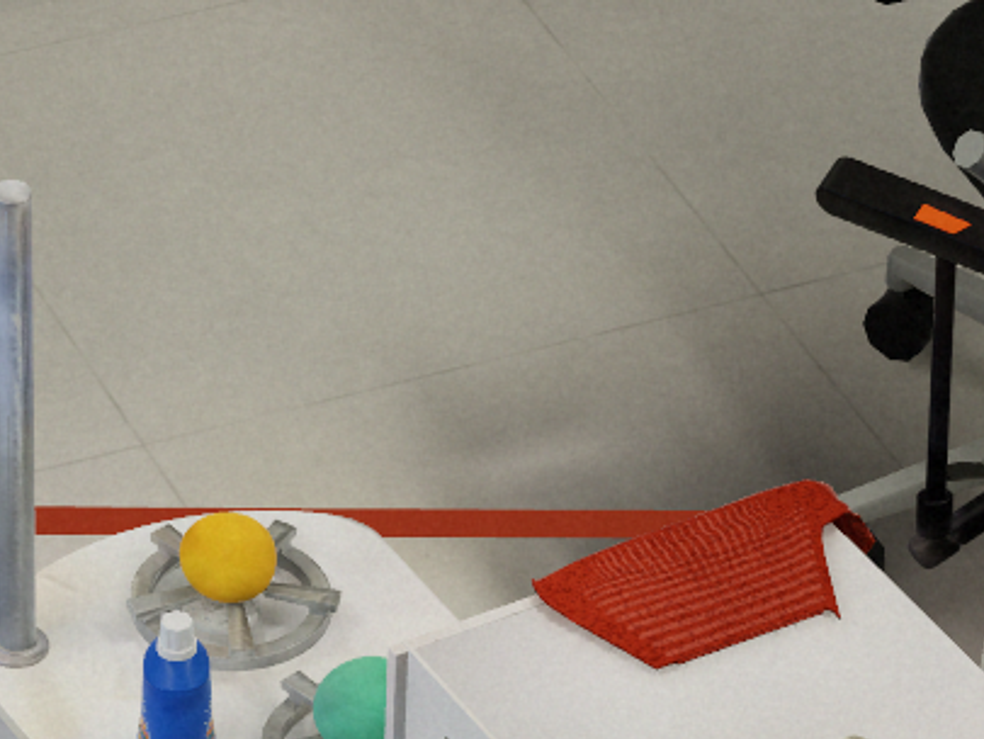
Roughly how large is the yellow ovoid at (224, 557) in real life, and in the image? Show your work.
Actual size ≈ 6.3 cm
Endpoints: (179, 557), (276, 557)
Apparent size = 276 - 179 = 97 px
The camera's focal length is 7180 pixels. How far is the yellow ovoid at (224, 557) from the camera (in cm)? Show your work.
Distance from the camera = focal length × actual size / apparent size = 7180 × 6.3 / 97 = 466.3 cm
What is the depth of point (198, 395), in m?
6.331
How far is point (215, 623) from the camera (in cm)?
467.5
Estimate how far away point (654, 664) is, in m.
4.064
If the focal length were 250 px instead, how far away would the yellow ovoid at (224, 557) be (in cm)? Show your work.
Distance from the camera = focal length × actual size / apparent size = 250 × 6.3 / 97 = 16.2 cm
